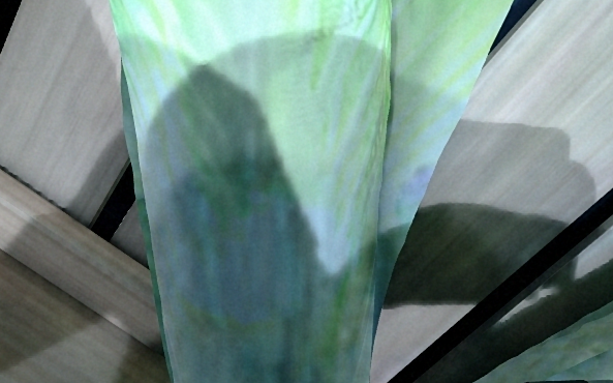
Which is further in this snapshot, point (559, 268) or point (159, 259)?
point (559, 268)

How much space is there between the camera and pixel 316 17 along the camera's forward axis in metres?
0.093

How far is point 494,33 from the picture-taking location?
0.098 metres

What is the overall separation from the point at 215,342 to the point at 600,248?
0.146 m

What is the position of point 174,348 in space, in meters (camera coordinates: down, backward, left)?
(0.045, -0.132, 0.038)

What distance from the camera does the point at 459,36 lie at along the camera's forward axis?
109 mm

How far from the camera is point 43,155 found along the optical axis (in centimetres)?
18.8

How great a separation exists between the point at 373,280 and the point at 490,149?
68 millimetres

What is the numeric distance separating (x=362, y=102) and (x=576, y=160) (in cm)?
10.1

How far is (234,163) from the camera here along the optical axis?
9.9 cm

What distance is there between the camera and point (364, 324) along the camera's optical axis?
0.135 m

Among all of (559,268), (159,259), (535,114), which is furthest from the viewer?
(559,268)

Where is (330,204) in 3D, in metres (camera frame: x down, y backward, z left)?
(0.003, -0.108, -0.005)

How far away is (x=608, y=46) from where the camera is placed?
15.4cm

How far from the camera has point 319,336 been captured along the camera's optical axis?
119 mm

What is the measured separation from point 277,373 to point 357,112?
0.067 m

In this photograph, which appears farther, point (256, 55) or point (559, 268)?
point (559, 268)

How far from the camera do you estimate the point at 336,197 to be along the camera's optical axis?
11.0 centimetres

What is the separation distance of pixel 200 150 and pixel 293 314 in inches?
1.78

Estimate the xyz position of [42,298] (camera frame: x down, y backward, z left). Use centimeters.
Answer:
(4.4, -18.5, 10.8)

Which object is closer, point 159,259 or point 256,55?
point 256,55

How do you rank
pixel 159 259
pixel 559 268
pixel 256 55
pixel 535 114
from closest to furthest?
pixel 256 55
pixel 159 259
pixel 535 114
pixel 559 268

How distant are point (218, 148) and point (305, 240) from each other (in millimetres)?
29
